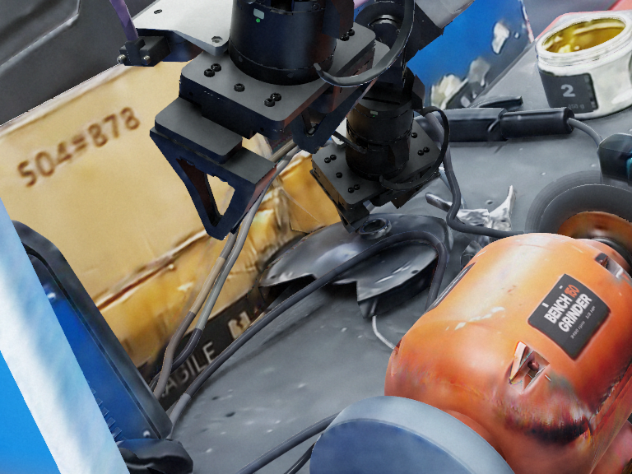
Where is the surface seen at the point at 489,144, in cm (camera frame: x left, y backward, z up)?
(-18.1, -157.8, 9.7)

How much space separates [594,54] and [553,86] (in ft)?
0.193

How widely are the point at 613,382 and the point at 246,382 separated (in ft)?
1.542

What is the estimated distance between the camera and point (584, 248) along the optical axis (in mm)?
951

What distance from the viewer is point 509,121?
1.552m

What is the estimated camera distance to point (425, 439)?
822mm

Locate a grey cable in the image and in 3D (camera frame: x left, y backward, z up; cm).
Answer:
(434, 290), at (-10.2, -130.1, -4.6)

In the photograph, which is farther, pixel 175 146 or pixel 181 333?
pixel 181 333

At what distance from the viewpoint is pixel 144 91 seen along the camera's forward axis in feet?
4.507

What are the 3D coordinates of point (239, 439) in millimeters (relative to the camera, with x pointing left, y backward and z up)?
(63, -1233, -166)

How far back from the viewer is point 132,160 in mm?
1359

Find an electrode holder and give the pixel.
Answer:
(490,128)

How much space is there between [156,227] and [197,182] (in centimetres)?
55.1

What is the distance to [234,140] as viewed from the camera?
78.8 cm

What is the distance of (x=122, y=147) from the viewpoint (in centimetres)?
135.4

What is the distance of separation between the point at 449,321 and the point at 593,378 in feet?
0.300

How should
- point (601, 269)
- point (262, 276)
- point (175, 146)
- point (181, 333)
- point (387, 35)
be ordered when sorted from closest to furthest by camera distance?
point (175, 146)
point (601, 269)
point (387, 35)
point (181, 333)
point (262, 276)

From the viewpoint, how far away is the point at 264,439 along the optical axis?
4.005 ft

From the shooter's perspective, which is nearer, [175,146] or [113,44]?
[175,146]
